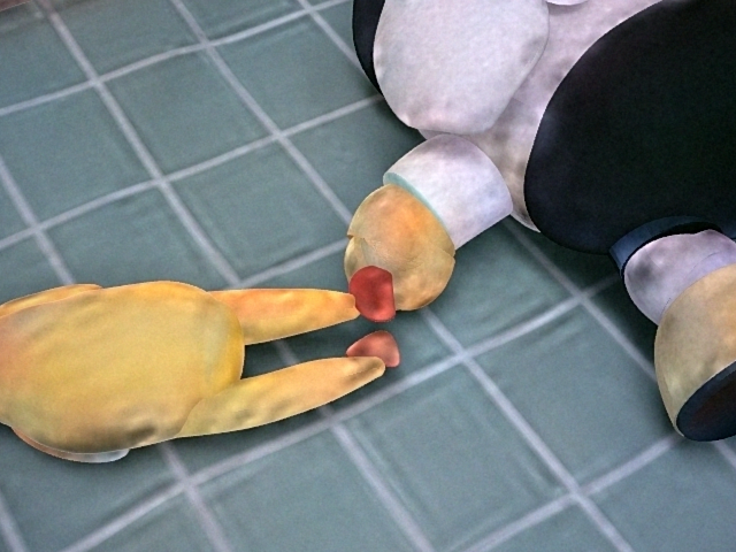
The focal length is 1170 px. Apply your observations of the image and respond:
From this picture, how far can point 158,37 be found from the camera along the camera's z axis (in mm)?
375

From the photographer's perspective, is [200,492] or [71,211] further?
[71,211]

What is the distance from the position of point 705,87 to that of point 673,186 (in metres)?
0.024

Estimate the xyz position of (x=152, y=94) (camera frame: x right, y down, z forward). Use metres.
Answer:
(-0.066, -0.055, 0.356)

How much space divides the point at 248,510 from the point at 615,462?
8.7 centimetres

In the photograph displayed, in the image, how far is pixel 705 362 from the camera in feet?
0.833

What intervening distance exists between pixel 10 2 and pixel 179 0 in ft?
0.200

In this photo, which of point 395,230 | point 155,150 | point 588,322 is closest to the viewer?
point 395,230

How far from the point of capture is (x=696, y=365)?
0.839ft

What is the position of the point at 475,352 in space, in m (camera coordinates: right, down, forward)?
(0.027, 0.019, 0.298)

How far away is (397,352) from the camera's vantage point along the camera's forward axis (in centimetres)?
28.0

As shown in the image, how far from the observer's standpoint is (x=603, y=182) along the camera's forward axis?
10.83 inches

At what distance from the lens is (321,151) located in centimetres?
34.4

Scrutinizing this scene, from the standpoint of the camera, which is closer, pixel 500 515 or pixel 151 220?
pixel 500 515

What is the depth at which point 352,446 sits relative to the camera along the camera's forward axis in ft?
0.911

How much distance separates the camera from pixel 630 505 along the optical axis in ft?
0.890

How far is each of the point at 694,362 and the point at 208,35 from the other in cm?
19.7
